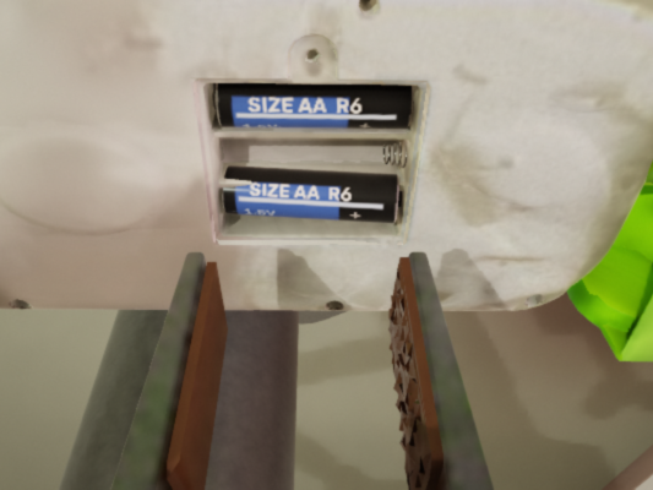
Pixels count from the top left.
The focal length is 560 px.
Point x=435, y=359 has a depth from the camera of 10.4 centimetres.
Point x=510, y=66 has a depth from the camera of 12.9 centimetres.
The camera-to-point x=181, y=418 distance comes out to 9.6 centimetres.
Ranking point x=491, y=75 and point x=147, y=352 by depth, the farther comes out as point x=147, y=352.
